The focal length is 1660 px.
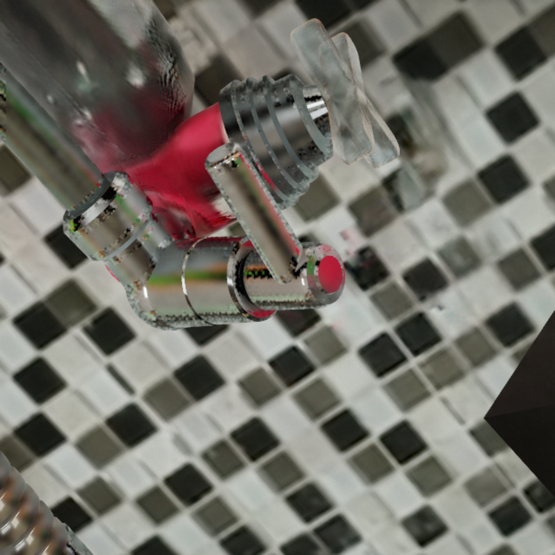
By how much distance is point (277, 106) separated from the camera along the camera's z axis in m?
0.510

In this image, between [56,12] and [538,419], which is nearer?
[538,419]

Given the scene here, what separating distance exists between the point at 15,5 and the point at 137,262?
8.4cm

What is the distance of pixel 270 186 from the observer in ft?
1.682

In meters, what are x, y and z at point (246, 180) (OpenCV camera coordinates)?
(-0.008, -0.025, 0.433)

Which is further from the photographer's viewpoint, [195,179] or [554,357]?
[195,179]

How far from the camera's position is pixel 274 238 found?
0.441m

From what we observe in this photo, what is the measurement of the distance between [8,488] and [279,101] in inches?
9.89

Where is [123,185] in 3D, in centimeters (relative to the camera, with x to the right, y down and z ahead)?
(-4.4, -2.6, 47.5)

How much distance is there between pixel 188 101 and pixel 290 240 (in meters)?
0.104

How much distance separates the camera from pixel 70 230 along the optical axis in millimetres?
476

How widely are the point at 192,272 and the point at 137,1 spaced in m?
0.095

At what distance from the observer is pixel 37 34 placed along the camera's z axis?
1.622 ft

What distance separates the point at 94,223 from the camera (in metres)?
0.472

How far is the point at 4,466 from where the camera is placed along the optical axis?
0.922ft

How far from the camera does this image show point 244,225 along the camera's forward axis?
0.441 m

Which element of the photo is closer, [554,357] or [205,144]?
[554,357]
